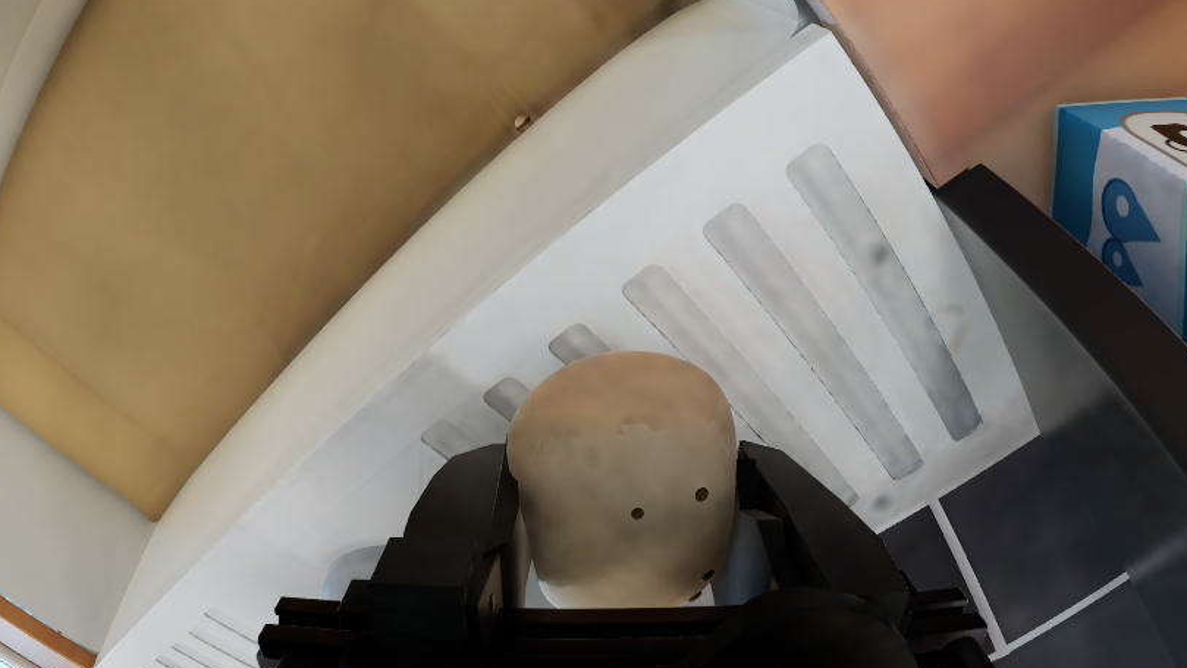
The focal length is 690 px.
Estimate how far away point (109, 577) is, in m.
0.269
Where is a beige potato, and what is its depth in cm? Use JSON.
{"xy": [624, 536], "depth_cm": 10.0}
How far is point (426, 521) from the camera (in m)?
0.095
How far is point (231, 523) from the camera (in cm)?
17.5
